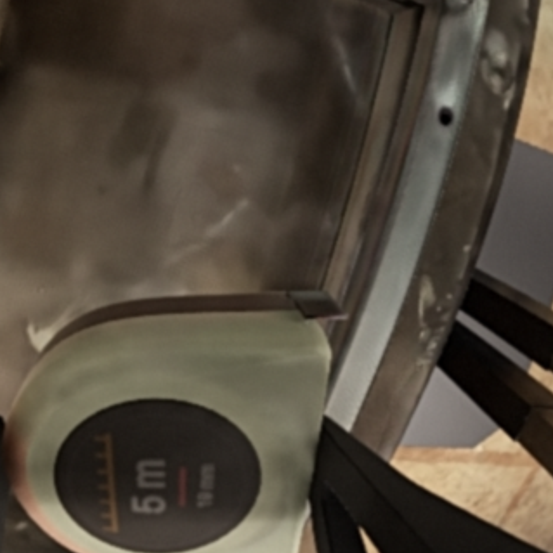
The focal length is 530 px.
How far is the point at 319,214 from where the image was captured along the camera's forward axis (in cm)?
18.6

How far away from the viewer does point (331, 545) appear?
3.71 inches

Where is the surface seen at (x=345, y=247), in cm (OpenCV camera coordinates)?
(2.4, -1.0, 17.8)

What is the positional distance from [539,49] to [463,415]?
833mm

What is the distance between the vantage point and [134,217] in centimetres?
17.2

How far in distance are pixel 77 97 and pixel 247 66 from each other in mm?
57

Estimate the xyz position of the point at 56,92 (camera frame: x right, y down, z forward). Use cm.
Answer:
(-7.0, -6.0, 15.4)

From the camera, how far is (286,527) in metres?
0.107

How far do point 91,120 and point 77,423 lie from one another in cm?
10.8

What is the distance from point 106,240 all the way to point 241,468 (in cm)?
10.3

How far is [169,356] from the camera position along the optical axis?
9.0cm

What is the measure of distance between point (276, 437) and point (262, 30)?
0.425 feet

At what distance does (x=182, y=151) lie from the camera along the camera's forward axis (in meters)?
0.169

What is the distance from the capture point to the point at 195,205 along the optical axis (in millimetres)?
176

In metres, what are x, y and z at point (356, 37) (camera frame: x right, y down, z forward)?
(0.030, -0.082, 0.171)

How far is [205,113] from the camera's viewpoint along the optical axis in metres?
0.167

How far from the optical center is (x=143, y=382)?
0.089 m
